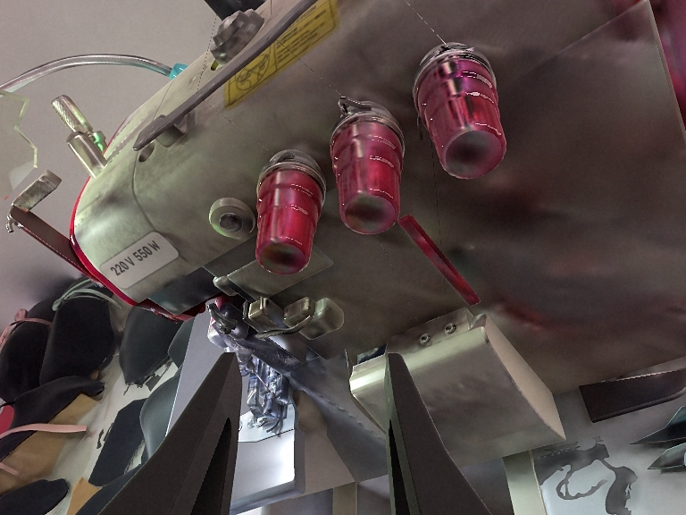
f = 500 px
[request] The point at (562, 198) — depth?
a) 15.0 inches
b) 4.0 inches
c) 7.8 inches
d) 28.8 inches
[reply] c
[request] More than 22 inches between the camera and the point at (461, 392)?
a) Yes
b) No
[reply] b
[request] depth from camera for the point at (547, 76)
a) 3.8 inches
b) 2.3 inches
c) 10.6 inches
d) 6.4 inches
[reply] d
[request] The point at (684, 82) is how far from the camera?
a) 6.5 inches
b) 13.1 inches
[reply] a
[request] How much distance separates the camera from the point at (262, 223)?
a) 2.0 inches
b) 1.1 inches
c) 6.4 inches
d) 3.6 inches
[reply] c
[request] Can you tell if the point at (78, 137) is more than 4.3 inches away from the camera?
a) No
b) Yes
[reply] b
